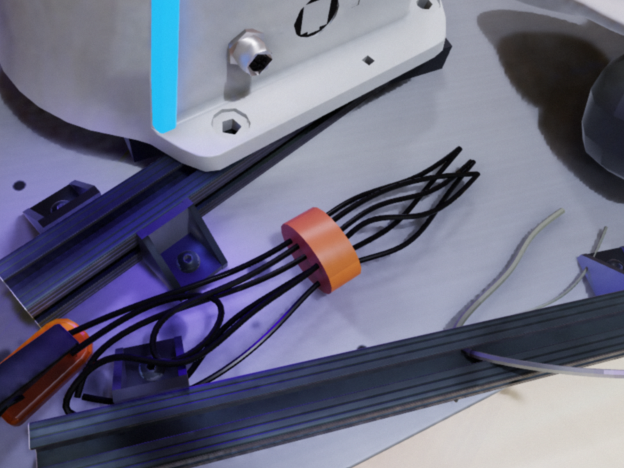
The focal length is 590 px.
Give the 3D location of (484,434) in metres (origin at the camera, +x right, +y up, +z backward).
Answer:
(0.073, -0.085, -0.251)

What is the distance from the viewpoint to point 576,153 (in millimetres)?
320

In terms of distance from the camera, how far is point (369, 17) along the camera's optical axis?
0.914 feet

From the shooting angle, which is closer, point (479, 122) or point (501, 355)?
point (501, 355)

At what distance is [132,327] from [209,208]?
67mm

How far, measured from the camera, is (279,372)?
218 millimetres

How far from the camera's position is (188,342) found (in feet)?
0.800

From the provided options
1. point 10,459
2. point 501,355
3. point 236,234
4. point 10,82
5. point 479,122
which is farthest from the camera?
point 479,122

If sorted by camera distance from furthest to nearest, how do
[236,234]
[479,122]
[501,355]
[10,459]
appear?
[479,122], [236,234], [501,355], [10,459]

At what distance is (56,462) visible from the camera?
0.663ft

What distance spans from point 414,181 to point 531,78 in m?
0.121

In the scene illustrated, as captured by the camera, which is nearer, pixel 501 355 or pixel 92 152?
pixel 501 355

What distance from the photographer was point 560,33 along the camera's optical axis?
14.37 inches

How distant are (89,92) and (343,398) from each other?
0.518 ft

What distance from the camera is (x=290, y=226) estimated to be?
0.248 metres

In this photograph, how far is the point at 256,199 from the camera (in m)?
0.280

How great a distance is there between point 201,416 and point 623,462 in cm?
18.1

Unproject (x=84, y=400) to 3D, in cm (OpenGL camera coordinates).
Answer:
(-8.5, -6.2, -22.1)

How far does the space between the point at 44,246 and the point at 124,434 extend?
7.9 centimetres

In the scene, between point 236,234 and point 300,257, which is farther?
point 236,234

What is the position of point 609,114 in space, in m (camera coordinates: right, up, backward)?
(0.143, 0.057, -0.281)

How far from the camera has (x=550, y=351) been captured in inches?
9.32

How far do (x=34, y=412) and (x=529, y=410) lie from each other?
20.3cm
